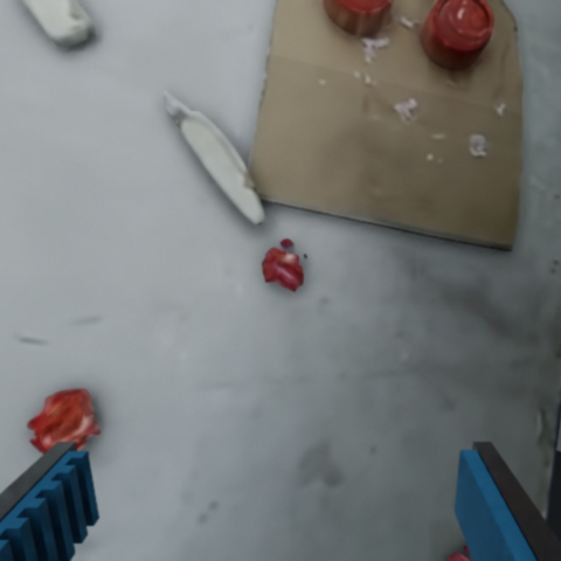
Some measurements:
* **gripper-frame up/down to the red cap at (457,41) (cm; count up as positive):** 13.4
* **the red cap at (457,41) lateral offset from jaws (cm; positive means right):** 8.2
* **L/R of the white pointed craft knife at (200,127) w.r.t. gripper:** left
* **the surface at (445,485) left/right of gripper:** right
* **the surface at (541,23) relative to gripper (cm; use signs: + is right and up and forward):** [14.9, 15.7, 22.1]
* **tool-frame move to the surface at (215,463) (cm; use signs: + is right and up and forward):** [-3.8, -6.0, 8.0]
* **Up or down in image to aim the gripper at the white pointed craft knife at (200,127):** up
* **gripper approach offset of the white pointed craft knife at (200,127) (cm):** 13.5
